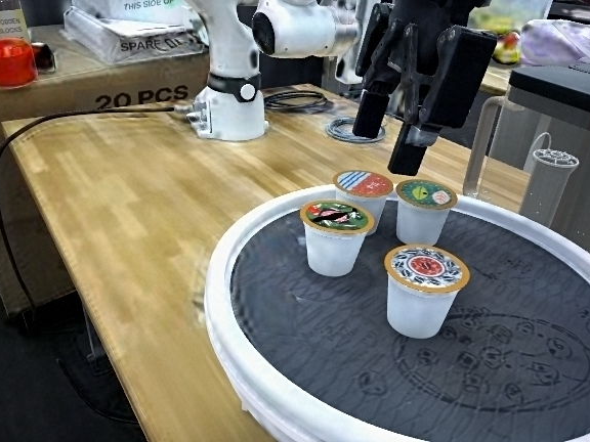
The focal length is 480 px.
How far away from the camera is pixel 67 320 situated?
1.61 meters

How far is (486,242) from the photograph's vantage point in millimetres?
415

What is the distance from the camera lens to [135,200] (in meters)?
0.84

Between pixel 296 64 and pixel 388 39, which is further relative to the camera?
pixel 296 64

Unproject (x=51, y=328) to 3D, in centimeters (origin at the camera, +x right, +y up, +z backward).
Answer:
(-80.1, -35.6, -157.4)

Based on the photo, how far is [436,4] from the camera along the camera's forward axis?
1.024ft

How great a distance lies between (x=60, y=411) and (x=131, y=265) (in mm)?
883

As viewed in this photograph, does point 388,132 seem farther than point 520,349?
Yes

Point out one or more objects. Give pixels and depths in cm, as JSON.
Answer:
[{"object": "cup", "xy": [420, 312], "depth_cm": 29.3}, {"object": "grey cable coil", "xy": [340, 137], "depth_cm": 115.4}, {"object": "red container", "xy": [1, 69], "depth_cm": 110.4}, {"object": "flat whitish package", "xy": [173, 41], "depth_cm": 143.6}, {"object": "water tank", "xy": [551, 157], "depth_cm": 45.4}]

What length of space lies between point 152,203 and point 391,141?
0.61 m

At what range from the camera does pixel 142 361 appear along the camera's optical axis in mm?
525

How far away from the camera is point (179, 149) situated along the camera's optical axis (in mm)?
1048

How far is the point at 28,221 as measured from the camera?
1.35 m

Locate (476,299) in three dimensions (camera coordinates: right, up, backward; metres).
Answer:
(0.130, -0.056, -0.346)

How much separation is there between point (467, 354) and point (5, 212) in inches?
52.96

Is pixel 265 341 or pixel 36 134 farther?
pixel 36 134

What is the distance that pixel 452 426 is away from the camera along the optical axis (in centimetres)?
25.1

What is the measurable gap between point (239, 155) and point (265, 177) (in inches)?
4.90
